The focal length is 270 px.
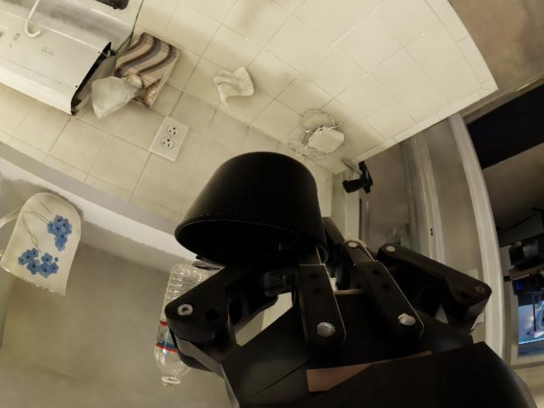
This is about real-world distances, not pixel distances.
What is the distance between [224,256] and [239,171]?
8.6 cm

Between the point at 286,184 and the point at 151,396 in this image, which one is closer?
the point at 286,184

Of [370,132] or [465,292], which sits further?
[370,132]

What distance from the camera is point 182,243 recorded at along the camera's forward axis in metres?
0.164

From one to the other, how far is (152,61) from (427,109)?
2.262 ft

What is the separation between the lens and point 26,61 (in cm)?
33.2

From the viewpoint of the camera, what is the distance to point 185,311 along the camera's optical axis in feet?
0.257

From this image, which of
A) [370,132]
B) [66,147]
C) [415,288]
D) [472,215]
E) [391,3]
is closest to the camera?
[415,288]

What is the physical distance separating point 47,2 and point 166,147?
55.7 cm

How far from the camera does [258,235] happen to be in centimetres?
20.3

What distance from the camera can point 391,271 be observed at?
11.6 cm

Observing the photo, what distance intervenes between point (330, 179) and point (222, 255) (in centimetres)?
77.0

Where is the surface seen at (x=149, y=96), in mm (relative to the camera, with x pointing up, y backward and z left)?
(245, -534, 281)

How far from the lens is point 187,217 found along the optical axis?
130 millimetres

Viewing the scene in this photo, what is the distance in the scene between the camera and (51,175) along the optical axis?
20.9 cm

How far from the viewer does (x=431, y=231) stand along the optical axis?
137.7cm

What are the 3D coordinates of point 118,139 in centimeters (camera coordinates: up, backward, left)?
(14.5, -53.2, 35.3)
